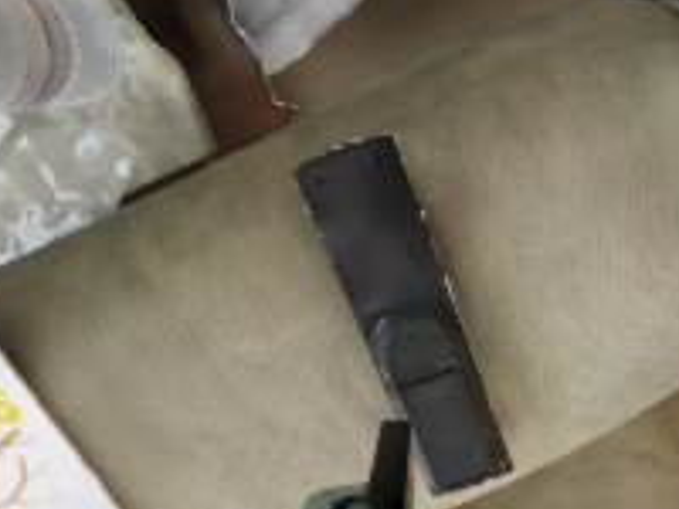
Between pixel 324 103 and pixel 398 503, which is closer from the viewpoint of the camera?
pixel 398 503

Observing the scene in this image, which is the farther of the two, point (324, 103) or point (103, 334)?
point (324, 103)

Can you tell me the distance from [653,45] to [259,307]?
240 millimetres

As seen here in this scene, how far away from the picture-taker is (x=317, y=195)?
0.334 metres

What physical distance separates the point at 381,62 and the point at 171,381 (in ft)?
2.433

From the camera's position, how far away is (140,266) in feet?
1.279

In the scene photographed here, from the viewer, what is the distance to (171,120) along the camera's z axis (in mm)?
492

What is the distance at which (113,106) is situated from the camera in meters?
0.493

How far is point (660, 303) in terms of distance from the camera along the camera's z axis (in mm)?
349

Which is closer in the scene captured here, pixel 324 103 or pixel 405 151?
pixel 405 151

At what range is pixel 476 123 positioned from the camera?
0.356 meters

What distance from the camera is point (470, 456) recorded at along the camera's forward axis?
13.61 inches

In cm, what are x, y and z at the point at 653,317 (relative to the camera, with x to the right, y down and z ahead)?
(17.2, 3.4, 35.2)

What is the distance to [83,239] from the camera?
1.408 feet

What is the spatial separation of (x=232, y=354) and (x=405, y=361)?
0.311 feet

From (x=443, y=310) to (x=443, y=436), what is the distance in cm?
6.6

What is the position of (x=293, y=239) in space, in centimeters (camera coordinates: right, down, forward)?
(-1.9, -0.5, 36.7)
